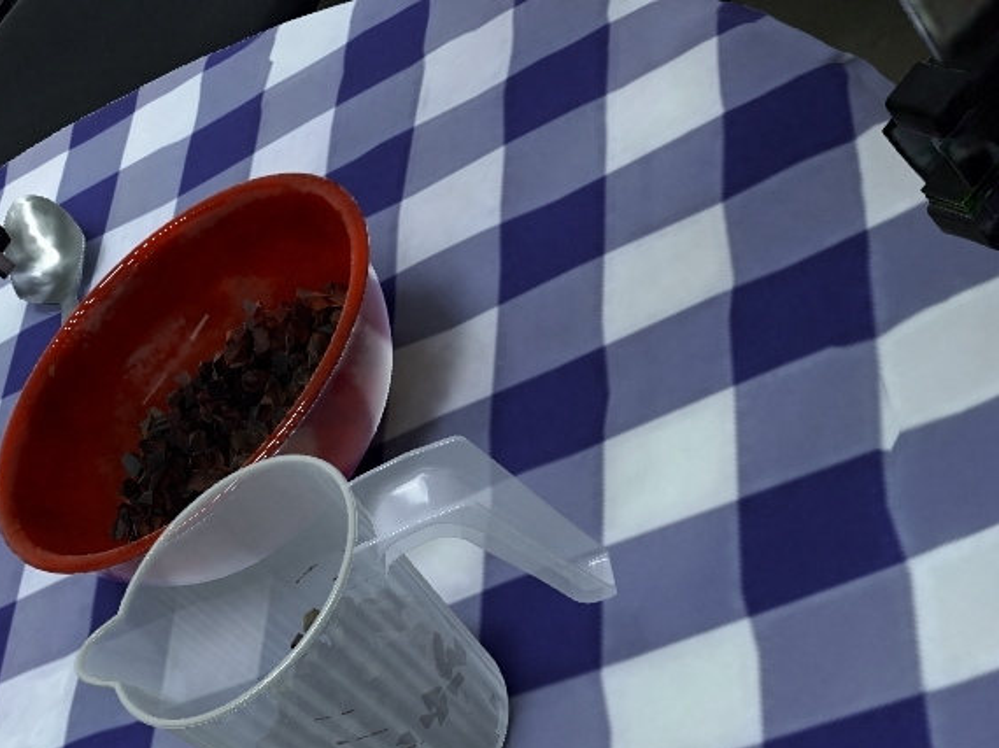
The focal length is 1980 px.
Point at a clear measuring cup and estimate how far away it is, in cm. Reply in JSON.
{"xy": [381, 656], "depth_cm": 50.3}
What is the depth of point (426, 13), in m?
0.81
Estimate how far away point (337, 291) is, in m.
0.67
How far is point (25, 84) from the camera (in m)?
1.75
